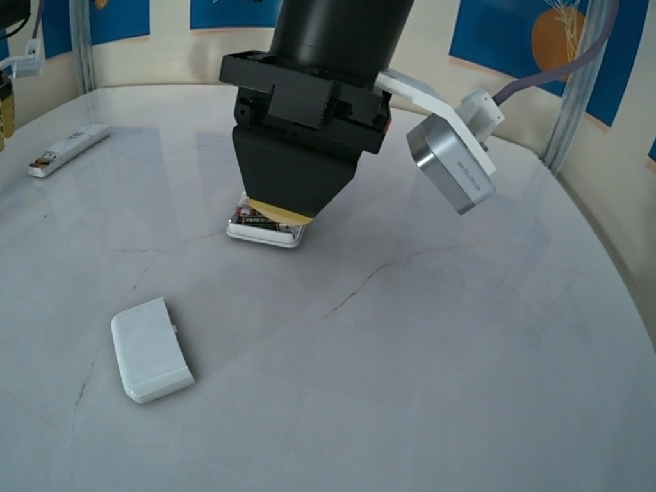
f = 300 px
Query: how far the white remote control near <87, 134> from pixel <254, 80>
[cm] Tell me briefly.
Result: roughly 38cm
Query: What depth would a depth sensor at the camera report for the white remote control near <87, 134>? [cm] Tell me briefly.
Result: Approximately 30cm.
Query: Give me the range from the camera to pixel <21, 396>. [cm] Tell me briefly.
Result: Depth: 9cm.
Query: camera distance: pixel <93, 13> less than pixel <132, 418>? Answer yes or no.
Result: no
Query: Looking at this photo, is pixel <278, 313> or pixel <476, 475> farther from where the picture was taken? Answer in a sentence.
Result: Pixel <278, 313> is the farther one.
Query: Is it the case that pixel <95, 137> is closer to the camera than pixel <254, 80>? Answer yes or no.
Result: no
